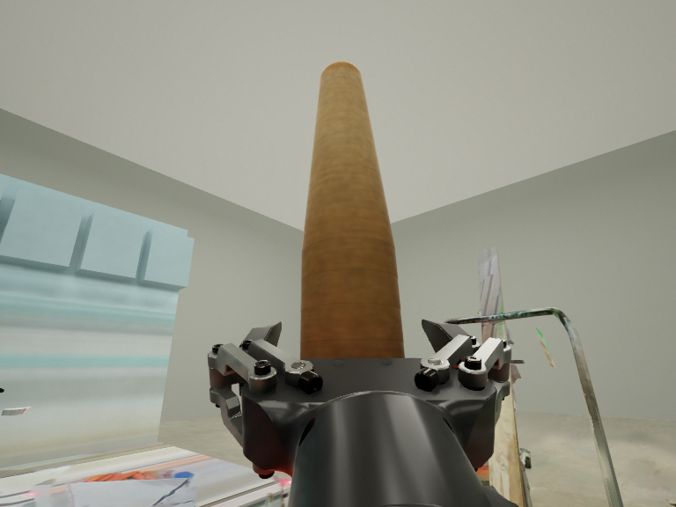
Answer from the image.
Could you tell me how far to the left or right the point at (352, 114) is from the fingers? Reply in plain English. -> Seen from the wrist camera, the point at (352, 114) is offset from the fingertips by 0.2 cm right.
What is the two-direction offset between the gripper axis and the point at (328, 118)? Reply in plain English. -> Aligning the claw with the point at (328, 118) in gripper coordinates takes 1.6 cm left and 15.1 cm up.
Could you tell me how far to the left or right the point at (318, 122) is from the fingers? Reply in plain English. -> Seen from the wrist camera, the point at (318, 122) is offset from the fingertips by 2.5 cm left.
